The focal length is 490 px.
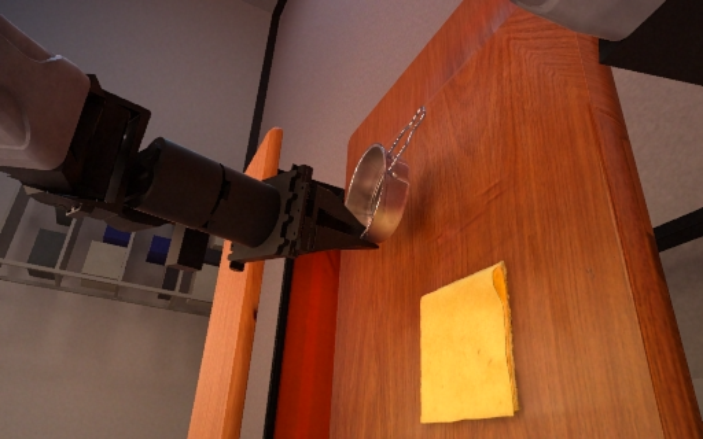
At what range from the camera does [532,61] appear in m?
0.388

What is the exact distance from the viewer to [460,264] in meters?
0.405

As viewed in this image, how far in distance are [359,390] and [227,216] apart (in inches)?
9.58

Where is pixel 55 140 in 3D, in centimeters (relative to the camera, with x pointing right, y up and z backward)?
(-16.7, 4.4, -27.7)

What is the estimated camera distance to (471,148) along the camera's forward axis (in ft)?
1.423

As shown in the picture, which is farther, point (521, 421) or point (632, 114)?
point (632, 114)

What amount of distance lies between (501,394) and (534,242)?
0.103 m

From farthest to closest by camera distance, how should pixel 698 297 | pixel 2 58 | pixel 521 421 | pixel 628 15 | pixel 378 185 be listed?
pixel 698 297 → pixel 378 185 → pixel 521 421 → pixel 2 58 → pixel 628 15

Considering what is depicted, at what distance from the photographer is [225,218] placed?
38.1 centimetres

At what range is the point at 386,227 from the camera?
44.1cm

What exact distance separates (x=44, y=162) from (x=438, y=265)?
304mm

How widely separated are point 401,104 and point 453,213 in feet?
0.693

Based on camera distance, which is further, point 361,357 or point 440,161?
point 361,357

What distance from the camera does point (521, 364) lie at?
1.046ft

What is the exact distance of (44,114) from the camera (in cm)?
26.7

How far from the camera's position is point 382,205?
0.429 m

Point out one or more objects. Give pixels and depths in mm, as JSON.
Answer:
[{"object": "silver metal vessel", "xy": [382, 205], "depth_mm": 429}, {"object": "yellow folded cloth", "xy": [467, 338], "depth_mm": 365}]

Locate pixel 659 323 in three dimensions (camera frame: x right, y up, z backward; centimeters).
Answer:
(15.7, -5.3, -25.0)
